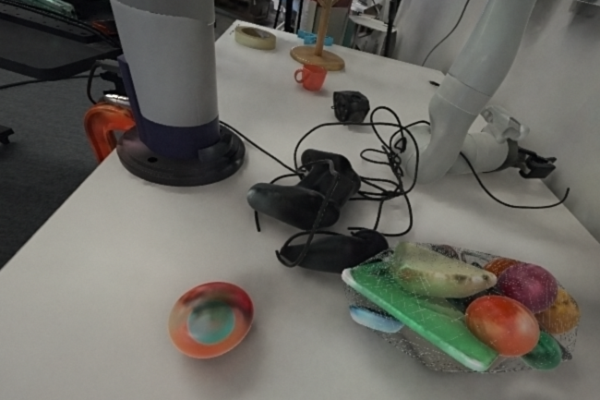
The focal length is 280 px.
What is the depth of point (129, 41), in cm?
26.9
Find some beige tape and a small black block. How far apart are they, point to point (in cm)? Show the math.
Beige tape: at (246, 36), depth ≈ 75.7 cm
Small black block: at (355, 103), depth ≈ 53.9 cm
Difference across the image ≈ 38.8 cm
Depth difference = 75.7 - 53.9 = 21.8 cm
Straight-line distance = √(difference across the image² + depth difference²) = √(38.8² + 21.8²) = 44.5 cm
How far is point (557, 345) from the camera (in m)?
0.224
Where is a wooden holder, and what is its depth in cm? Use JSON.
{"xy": [299, 54], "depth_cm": 78.3}
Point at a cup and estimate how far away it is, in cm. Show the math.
Pixel: (314, 77)
Opposite edges: (295, 72), (323, 81)
Apparent size = √((323 - 295)² + (81 - 72)²) = 29 px
Actual size ≈ 6.8 cm
Depth = focal length · actual size / apparent size = 280 · 6.8 / 29 = 65.7 cm
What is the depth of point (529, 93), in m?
0.670
